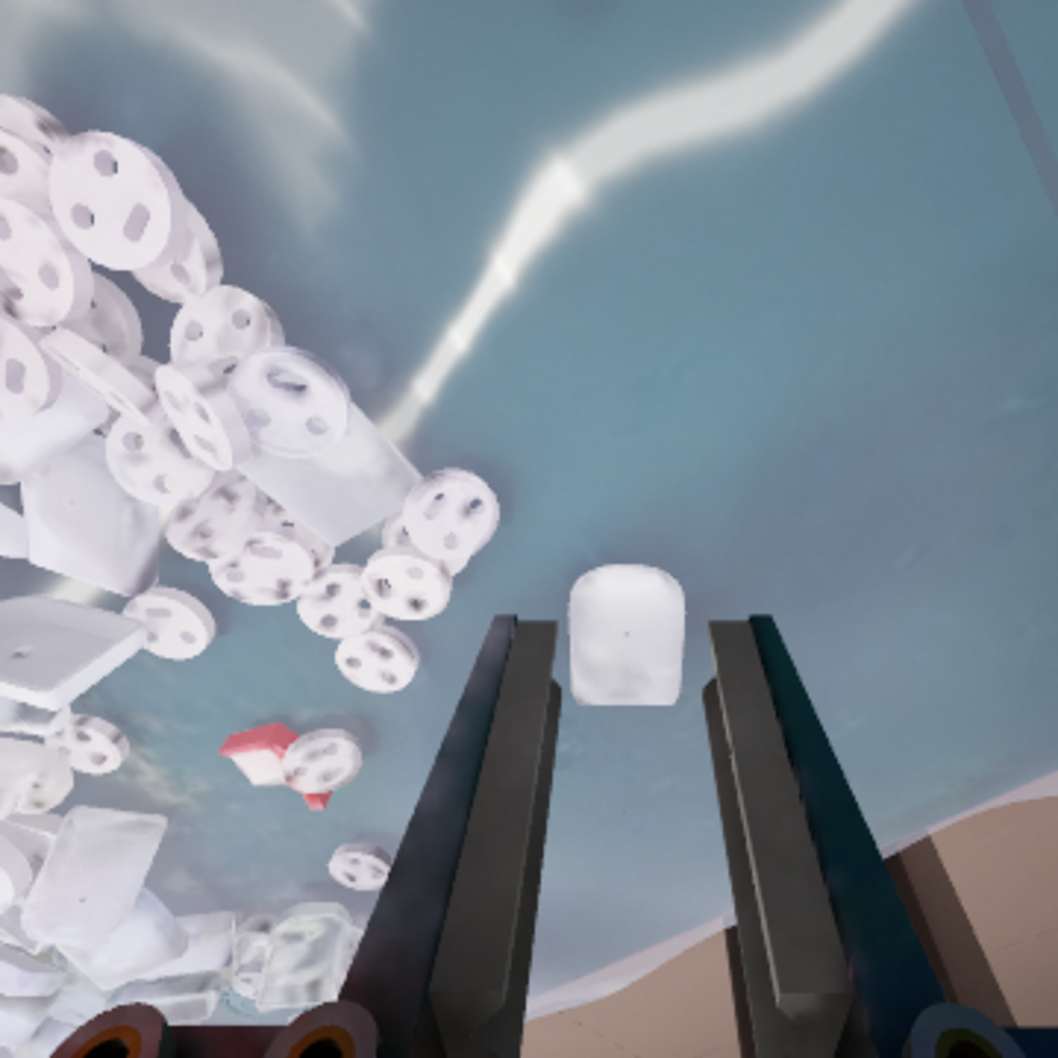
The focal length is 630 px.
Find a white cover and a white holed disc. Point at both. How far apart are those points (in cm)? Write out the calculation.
White cover: pixel (650, 671), depth ≈ 12.5 cm
White holed disc: pixel (101, 195), depth ≈ 8.8 cm
Gap in the image plane ≈ 10.9 cm
Depth gap = 12.5 − 8.8 = 3.7 cm
Total distance = √(gap in the image plane² + depth gap²) = √(10.9² + 3.7²) = 11.5 cm
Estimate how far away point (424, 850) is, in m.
0.08
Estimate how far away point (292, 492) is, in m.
0.11
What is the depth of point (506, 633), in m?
0.11
